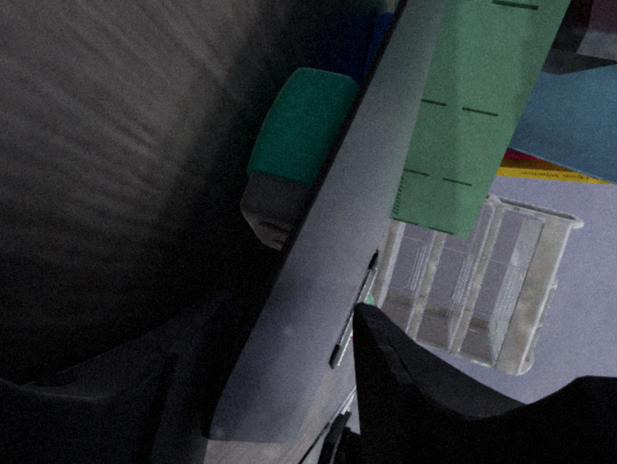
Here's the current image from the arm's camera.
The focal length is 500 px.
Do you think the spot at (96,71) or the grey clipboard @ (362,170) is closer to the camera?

The spot at (96,71).

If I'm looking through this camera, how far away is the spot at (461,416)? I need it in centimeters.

6.4 cm.

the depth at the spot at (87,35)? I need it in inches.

2.9 in.

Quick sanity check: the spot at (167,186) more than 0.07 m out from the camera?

Yes.

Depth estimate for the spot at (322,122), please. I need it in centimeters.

14.1 cm.

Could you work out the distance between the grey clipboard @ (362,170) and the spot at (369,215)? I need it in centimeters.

8.0 cm.

